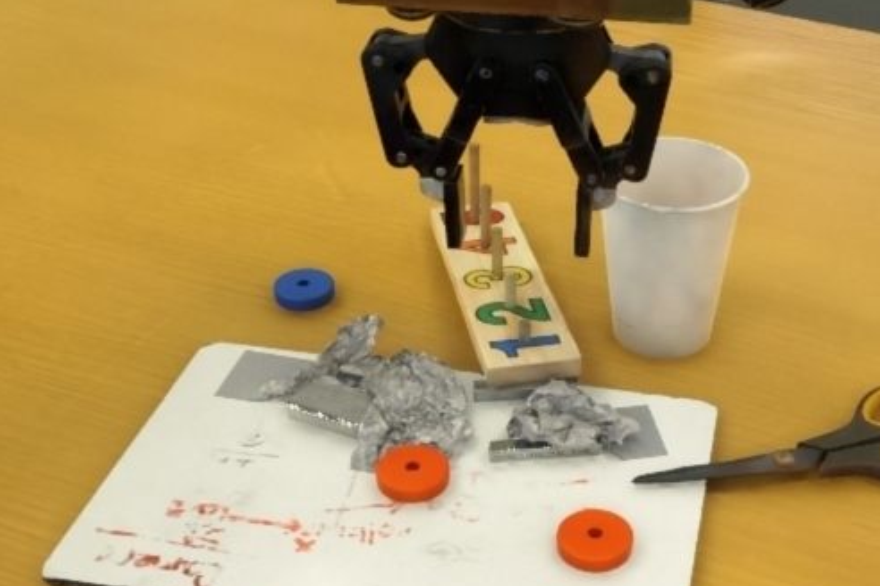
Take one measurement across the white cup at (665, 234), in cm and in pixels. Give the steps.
Physical size ≈ 13.0 cm
Edges: (635, 353), (690, 139)
Apparent size = √((690 − 635)² + (353 − 139)²) = 221 px
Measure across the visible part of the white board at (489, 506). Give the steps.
Physical size ≈ 29.9 cm
Edges: (123, 455), (697, 535)
Apparent size = √((697 − 123)² + (535 − 455)²) = 580 px
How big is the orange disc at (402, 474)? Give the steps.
Physical size ≈ 3.7 cm
Edges: (375, 474), (450, 474)
Apparent size = 450 − 375 = 75 px
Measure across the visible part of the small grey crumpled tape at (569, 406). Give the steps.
Physical size ≈ 6.6 cm
Edges: (520, 407), (640, 428)
Apparent size = √((640 − 520)² + (428 − 407)²) = 122 px
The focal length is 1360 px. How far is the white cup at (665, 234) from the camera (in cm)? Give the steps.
Depth = focal length × physical size ÷ apparent size = 1360 × 13.0 ÷ 221 = 80.0 cm
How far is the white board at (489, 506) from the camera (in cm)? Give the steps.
Depth = focal length × physical size ÷ apparent size = 1360 × 29.9 ÷ 580 = 70.1 cm
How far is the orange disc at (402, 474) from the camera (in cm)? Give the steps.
Depth = focal length × physical size ÷ apparent size = 1360 × 3.7 ÷ 75 = 67.1 cm
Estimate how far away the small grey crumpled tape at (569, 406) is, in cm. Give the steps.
Depth = focal length × physical size ÷ apparent size = 1360 × 6.6 ÷ 122 = 73.6 cm
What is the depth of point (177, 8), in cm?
121.7
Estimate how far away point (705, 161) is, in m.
0.80
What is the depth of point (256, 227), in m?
0.91
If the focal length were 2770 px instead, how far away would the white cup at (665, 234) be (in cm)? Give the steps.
Depth = focal length × physical size ÷ apparent size = 2770 × 13.0 ÷ 221 = 162.9 cm
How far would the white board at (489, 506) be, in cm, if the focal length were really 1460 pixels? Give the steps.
Depth = focal length × physical size ÷ apparent size = 1460 × 29.9 ÷ 580 = 75.3 cm
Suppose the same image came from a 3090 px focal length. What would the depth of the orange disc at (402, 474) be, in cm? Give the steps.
Depth = focal length × physical size ÷ apparent size = 3090 × 3.7 ÷ 75 = 152.4 cm
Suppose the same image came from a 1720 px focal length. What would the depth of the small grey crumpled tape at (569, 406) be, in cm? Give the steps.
Depth = focal length × physical size ÷ apparent size = 1720 × 6.6 ÷ 122 = 93.0 cm
